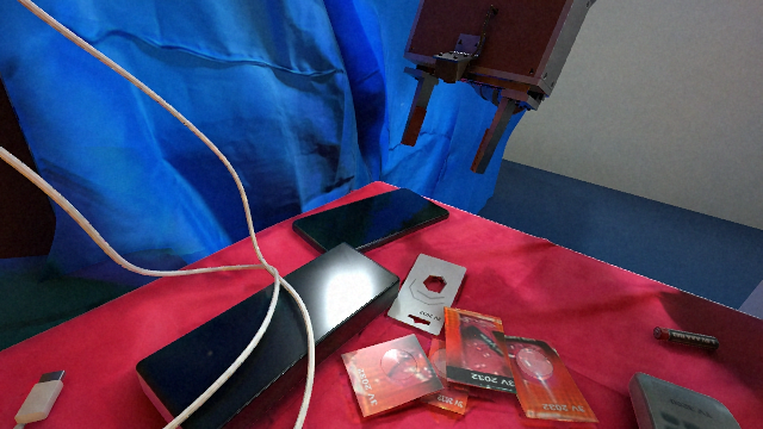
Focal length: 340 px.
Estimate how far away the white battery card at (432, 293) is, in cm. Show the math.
Real size ~ 4.2 cm
Endpoints: (404, 282), (451, 302)
Size in pixels = sqrt((451 - 404)**2 + (302 - 282)**2) = 51 px
Depth = focal length * real size / size in pixels = 340 * 4.2 / 51 = 28.0 cm
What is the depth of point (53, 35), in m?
0.23
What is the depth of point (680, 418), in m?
0.19
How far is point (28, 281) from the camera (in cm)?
26.3
